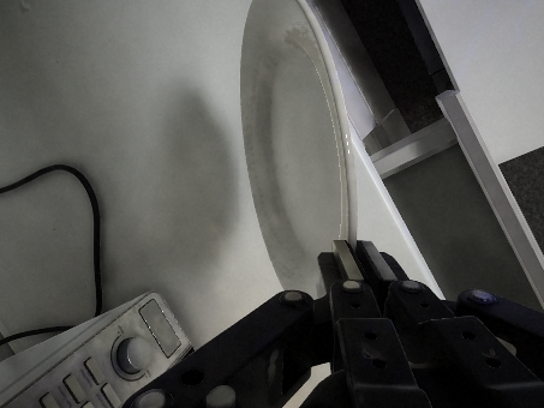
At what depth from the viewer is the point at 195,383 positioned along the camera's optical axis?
84 mm

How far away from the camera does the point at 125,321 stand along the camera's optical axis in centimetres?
38.5

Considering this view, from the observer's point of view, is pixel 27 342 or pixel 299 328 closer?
pixel 299 328

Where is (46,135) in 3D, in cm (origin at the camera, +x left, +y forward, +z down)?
(25.5, 44.9, -7.8)

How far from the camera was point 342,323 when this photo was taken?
9.0 centimetres

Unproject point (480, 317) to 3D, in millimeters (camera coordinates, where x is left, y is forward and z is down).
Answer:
(-57, 105, 31)

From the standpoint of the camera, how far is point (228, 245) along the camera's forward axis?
1.339 ft

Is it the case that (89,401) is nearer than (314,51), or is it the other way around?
(314,51)

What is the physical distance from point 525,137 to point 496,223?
0.122 metres

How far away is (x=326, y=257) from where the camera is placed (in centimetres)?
15.1

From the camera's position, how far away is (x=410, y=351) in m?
0.102

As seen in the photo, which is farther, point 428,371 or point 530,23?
point 530,23

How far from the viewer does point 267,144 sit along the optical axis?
0.296 meters

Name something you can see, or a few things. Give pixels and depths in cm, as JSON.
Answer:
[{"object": "black power cable", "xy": [76, 172], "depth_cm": 43.2}, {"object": "white plate", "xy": [294, 161], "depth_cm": 25.2}]

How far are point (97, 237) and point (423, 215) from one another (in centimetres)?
41.2

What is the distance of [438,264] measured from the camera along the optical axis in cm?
53.6

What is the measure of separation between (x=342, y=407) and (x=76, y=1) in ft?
1.457

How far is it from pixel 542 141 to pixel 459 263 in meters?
0.186
